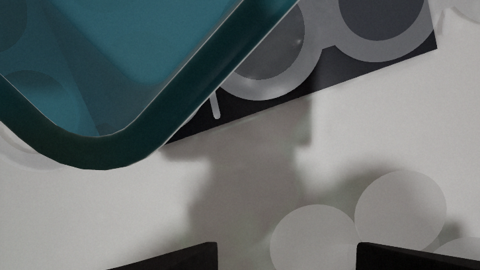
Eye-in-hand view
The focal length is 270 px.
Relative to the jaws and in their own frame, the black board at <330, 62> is 3.8 cm to the right, 6.8 cm up and 10.4 cm forward.
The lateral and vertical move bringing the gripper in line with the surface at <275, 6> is 0.2 cm to the left and 6.7 cm up.
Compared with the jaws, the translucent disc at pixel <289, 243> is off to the right.
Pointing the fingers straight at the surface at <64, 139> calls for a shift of 6.7 cm to the left and 2.9 cm up.
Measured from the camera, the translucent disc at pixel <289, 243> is 18.2 cm away.
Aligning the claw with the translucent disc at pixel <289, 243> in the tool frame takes 1.7 cm to the right and 5.1 cm down.
